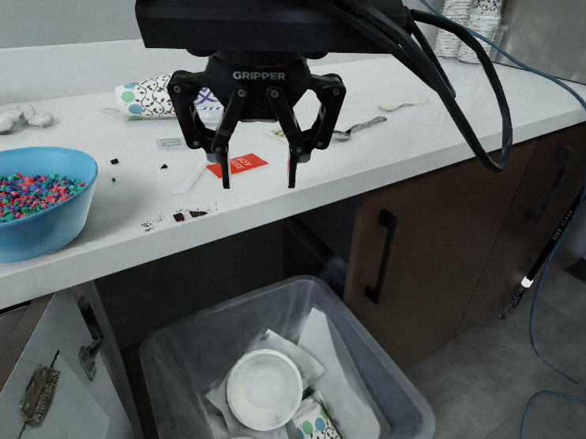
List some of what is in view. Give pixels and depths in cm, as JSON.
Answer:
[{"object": "grey printed packet", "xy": [172, 141], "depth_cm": 64.5}, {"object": "blue bowl", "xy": [36, 238], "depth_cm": 37.5}, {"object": "disposable bowl", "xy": [255, 378], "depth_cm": 82.5}]

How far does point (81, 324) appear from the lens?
478 mm

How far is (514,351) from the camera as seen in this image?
1.348 m

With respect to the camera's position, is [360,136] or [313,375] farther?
[313,375]

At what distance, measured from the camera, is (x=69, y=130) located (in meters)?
0.678

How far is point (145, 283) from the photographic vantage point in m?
1.212

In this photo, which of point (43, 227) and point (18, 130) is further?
point (18, 130)

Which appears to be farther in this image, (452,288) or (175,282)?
(175,282)

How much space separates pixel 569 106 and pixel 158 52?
961 mm

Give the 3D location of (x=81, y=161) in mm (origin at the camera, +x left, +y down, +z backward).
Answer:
(260, -72, -463)

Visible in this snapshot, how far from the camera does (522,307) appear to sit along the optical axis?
1520mm

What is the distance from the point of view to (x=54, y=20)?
76.8 cm

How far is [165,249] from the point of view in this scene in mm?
465

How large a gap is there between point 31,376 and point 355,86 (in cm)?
87.3

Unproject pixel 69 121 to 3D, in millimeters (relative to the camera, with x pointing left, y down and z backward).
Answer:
(426, -187, -715)

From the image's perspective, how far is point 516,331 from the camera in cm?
142.3

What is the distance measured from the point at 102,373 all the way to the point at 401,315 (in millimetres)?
689

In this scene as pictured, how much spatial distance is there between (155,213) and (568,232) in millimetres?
1437
